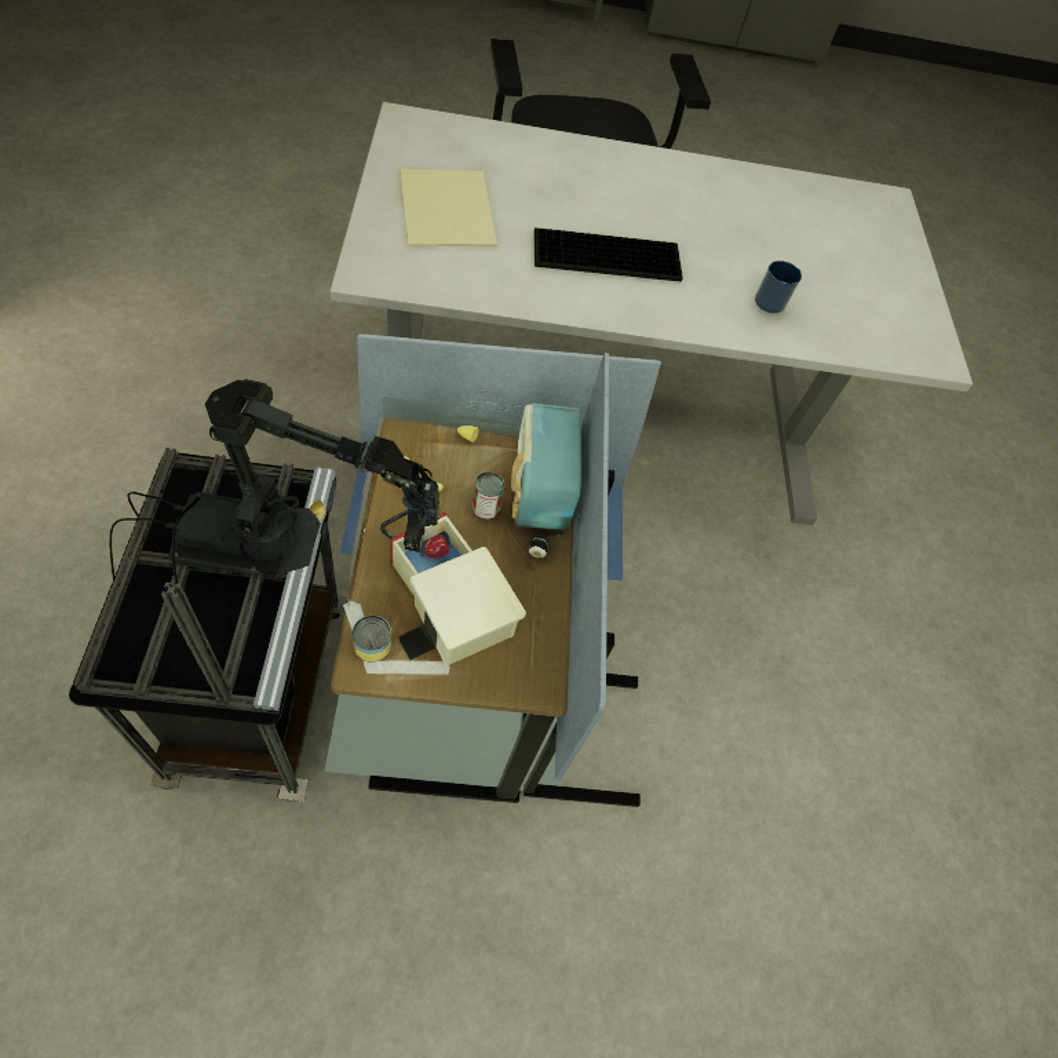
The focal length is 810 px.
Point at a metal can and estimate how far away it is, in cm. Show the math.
Position in the image: (372, 634)
Edges: (371, 614), (371, 662)
Span in the image = 662 - 614 = 48 px
True span ≈ 8.3 cm
Distance from the camera = focal length × true span / span in the image = 810 × 8.3 / 48 = 140.1 cm
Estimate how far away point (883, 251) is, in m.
2.124
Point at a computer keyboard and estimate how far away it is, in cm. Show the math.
Position in the image: (637, 262)
Edges: (534, 247), (680, 262)
Span in the image = √((680 - 534)² + (262 - 247)²) = 147 px
True span ≈ 35.7 cm
Distance from the camera = focal length × true span / span in the image = 810 × 35.7 / 147 = 196.7 cm
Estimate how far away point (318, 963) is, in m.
1.717
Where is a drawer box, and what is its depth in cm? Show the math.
Position in the image: (455, 604)
Edges: (435, 566), (474, 652)
Span in the image = √((474 - 435)² + (652 - 566)²) = 94 px
True span ≈ 16.8 cm
Distance from the camera = focal length × true span / span in the image = 810 × 16.8 / 94 = 144.8 cm
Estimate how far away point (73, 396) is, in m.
2.401
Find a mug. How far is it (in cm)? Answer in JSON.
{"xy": [781, 289], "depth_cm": 186.5}
